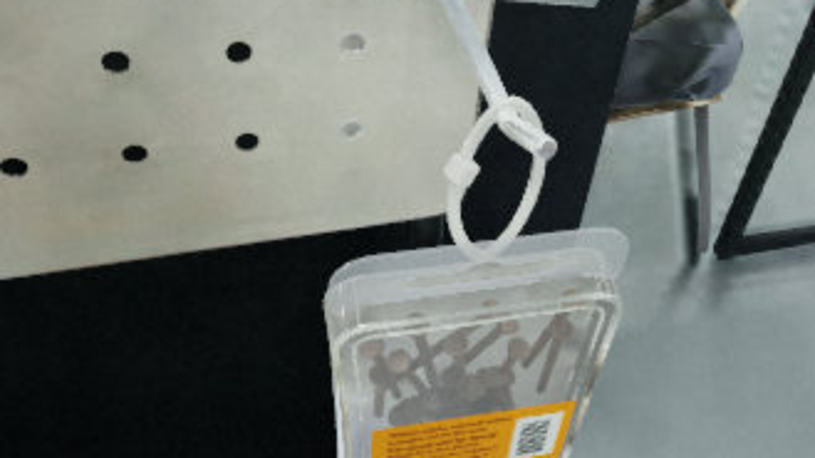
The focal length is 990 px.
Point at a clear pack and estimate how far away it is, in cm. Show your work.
Pixel: (484, 380)
Endpoints: (327, 321), (619, 296)
Apparent size = sqrt((619 - 327)**2 + (321 - 296)**2) = 293 px
Physical size ~ 6.1 cm
Depth = focal length * physical size / apparent size = 990 * 6.1 / 293 = 20.6 cm
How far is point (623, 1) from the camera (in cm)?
32.8
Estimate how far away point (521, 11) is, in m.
0.32
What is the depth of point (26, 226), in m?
0.27
